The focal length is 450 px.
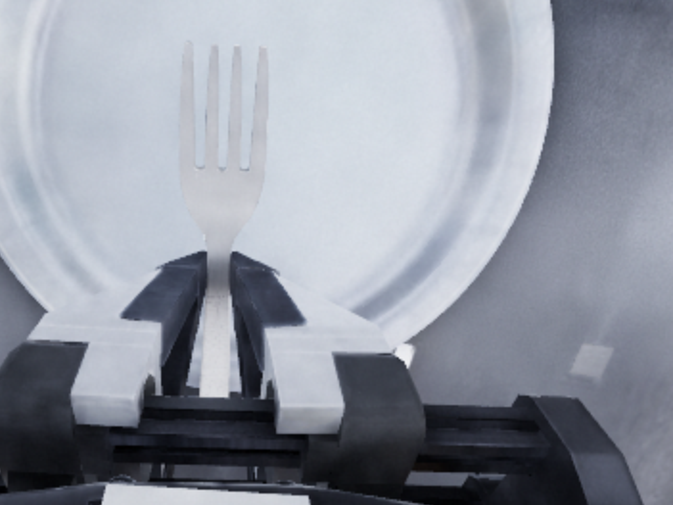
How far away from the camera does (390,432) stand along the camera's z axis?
0.269ft

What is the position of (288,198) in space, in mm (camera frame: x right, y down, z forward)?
(-26, -26, 228)

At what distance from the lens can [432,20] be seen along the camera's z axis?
228 millimetres

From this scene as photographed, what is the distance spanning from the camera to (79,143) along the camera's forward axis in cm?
19.6

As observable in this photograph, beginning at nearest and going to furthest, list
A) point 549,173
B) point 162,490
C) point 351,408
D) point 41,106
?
point 162,490, point 351,408, point 41,106, point 549,173

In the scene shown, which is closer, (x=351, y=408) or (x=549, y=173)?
(x=351, y=408)

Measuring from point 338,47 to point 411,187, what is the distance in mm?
74

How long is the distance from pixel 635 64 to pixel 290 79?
0.161 metres

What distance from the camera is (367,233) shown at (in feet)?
0.797

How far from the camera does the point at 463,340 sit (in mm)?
272

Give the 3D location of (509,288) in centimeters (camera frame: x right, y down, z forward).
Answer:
(8.7, 2.1, 27.1)

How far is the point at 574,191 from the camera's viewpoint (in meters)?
0.266

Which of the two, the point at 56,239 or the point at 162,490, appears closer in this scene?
the point at 162,490

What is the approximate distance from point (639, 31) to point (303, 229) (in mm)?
175

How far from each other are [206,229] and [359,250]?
11.1 cm

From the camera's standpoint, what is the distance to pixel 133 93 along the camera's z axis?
0.199 metres

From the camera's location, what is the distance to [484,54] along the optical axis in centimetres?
23.2
